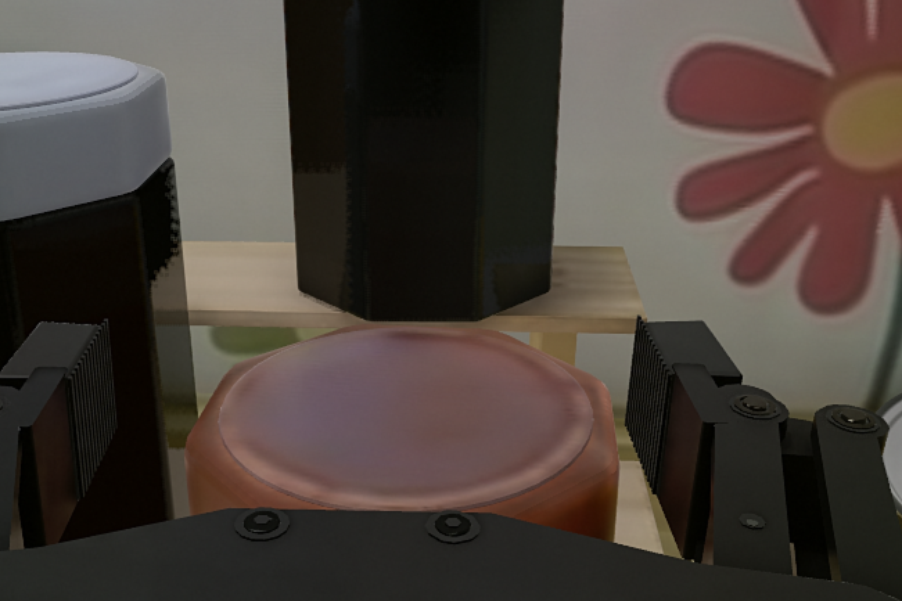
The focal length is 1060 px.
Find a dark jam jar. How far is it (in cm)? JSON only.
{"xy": [477, 54], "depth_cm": 24.7}
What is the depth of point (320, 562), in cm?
8.7
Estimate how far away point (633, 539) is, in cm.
25.8
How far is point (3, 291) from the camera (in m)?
0.208
